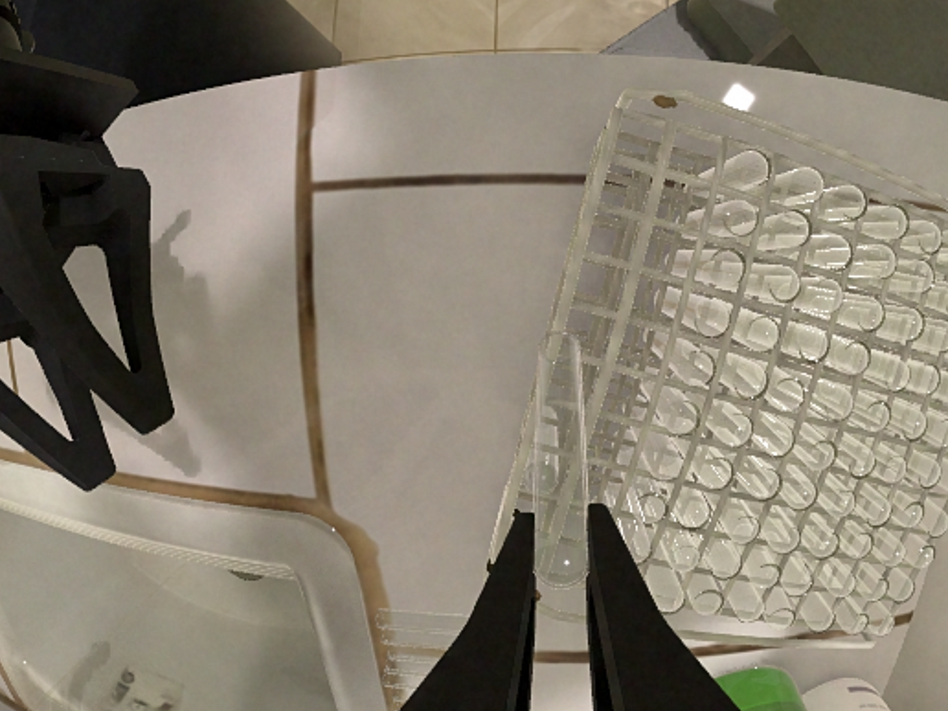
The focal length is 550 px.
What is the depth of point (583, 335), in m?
0.24
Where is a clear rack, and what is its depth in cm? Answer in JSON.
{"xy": [829, 544], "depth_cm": 17.3}
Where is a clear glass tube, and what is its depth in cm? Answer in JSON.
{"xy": [559, 473], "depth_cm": 10.8}
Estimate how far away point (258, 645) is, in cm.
50.1
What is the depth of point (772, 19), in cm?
68.6
